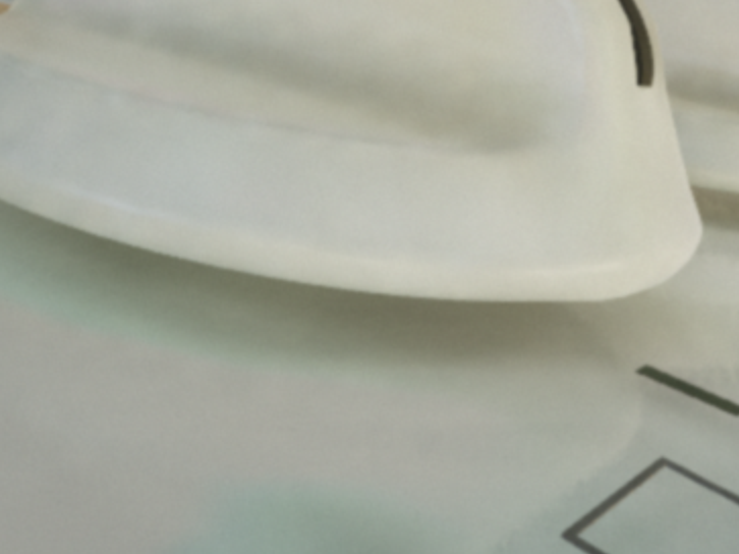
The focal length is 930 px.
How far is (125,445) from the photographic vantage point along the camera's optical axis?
3.9 cm

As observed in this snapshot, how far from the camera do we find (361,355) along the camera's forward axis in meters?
0.053

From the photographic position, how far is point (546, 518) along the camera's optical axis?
0.042 metres

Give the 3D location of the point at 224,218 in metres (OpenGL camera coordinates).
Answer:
(-0.008, 0.003, -0.048)

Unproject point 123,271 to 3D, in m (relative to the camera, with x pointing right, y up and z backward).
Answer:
(-0.016, 0.000, -0.057)

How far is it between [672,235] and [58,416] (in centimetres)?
3.9

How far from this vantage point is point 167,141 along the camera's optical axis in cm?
4.9

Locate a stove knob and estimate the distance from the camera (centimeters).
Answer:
[418,153], 5.2 centimeters

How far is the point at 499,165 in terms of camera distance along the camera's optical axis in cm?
5.4

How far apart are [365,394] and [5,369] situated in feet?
0.059

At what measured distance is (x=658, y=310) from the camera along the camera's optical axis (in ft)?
0.244

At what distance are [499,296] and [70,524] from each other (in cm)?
2.7

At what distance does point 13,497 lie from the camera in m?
0.033

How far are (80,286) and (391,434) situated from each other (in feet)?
0.068

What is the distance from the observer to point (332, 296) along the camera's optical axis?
0.201ft

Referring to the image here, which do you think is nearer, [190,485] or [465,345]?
[190,485]
